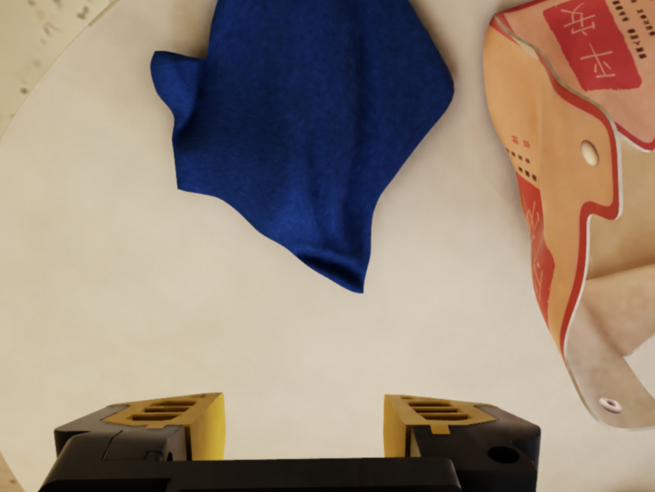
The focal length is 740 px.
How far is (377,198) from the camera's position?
16.52 inches

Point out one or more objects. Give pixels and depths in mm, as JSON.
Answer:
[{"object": "blue cloth", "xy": [250, 124], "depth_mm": 383}]

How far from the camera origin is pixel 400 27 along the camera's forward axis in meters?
0.381

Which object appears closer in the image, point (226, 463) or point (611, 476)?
point (226, 463)

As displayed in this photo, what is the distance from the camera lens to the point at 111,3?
1.270 feet

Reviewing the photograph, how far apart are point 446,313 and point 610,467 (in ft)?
0.675

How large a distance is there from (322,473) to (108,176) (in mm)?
350

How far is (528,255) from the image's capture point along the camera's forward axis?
0.473 metres

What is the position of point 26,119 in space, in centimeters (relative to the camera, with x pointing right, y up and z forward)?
(-17.1, 7.2, 42.0)

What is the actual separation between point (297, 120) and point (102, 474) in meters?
0.278

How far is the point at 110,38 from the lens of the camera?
0.396 metres

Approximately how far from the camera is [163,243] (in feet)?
1.527

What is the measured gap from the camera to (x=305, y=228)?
1.307 ft

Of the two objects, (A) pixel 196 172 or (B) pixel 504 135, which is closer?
(A) pixel 196 172

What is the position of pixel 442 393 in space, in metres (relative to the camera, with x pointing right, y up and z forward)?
(0.083, -0.106, 0.537)

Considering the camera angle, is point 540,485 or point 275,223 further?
point 540,485

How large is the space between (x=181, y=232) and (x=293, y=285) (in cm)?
8.0

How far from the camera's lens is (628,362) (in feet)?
1.713
